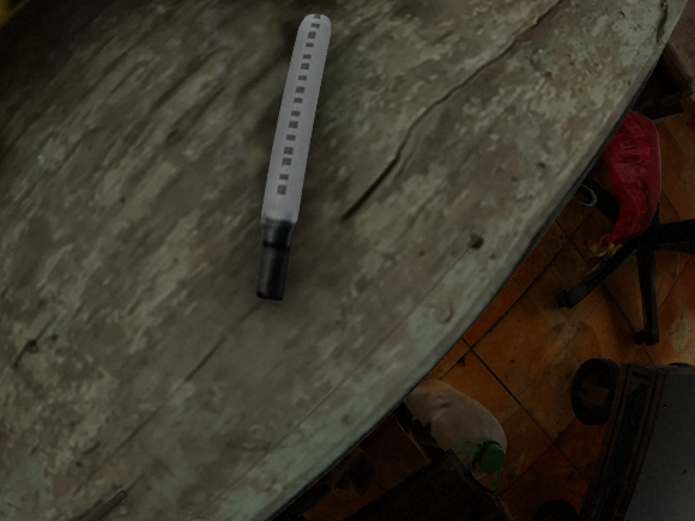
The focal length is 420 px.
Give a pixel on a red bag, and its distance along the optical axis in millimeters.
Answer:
[624,173], 806 millimeters

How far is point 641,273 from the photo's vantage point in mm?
926

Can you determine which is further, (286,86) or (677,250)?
(677,250)

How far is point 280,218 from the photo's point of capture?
0.563ft

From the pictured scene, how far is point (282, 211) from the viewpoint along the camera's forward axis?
0.563 ft

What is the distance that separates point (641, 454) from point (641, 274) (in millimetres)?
526

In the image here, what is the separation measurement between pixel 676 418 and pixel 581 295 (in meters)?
0.41

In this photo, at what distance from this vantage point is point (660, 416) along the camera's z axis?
579mm

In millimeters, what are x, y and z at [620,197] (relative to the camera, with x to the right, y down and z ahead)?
(628, -138, 819)

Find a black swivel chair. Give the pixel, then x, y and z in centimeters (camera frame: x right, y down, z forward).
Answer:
[680, 230], at (77.7, -5.7, 76.6)

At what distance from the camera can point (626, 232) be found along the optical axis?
0.82 m

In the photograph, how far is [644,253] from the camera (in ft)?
2.97

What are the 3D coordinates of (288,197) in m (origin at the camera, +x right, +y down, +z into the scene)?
(-0.025, -0.026, 0.172)

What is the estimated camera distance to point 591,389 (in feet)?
2.83

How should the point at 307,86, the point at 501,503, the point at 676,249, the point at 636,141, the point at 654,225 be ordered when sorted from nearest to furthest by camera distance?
1. the point at 307,86
2. the point at 501,503
3. the point at 636,141
4. the point at 654,225
5. the point at 676,249

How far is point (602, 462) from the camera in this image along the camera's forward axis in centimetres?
68.7

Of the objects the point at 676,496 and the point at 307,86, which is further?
the point at 676,496

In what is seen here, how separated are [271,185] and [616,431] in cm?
84.7

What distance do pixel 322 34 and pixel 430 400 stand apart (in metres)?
0.75
